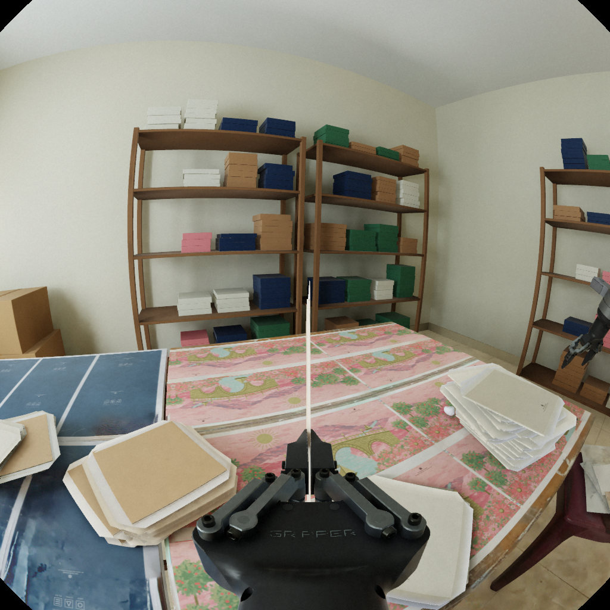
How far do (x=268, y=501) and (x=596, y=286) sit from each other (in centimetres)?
81.1

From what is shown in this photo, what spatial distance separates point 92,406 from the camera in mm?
542

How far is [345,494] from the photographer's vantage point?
0.101 m

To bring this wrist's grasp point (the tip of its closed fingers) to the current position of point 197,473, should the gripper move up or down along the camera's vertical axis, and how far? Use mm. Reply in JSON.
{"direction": "down", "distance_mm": 170}

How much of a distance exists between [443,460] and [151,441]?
1.810 ft

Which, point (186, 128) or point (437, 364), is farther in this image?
point (186, 128)

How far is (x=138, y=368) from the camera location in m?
0.775

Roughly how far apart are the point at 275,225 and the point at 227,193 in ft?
1.360

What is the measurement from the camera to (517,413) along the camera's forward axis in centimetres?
38.8

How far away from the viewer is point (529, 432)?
0.363 m

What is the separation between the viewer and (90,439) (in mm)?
429

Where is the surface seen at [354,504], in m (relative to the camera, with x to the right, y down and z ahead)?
(0.020, 0.082, 0.094)

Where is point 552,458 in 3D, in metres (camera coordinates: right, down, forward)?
(0.528, 0.328, 0.371)

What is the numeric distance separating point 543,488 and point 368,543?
0.541 m

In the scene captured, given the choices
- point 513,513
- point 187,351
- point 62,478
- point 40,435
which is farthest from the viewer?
point 187,351

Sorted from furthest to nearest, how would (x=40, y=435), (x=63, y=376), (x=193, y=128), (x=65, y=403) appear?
1. (x=193, y=128)
2. (x=63, y=376)
3. (x=65, y=403)
4. (x=40, y=435)

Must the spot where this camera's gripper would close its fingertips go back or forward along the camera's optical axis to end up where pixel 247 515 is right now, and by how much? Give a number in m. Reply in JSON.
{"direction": "back", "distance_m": 0.109}

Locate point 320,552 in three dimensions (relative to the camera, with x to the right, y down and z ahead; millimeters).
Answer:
(5, 88, 73)

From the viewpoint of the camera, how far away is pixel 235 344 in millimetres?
1032

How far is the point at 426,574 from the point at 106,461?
511 mm

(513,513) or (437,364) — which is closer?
(513,513)

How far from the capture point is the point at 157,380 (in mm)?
720

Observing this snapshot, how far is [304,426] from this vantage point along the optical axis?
57.4 centimetres

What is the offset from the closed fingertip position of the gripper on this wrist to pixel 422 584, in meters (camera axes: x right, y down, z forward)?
(0.145, 0.256, 0.010)

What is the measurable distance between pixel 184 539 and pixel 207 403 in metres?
0.379

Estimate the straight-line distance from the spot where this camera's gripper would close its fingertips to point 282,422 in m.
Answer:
0.430

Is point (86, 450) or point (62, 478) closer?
point (62, 478)
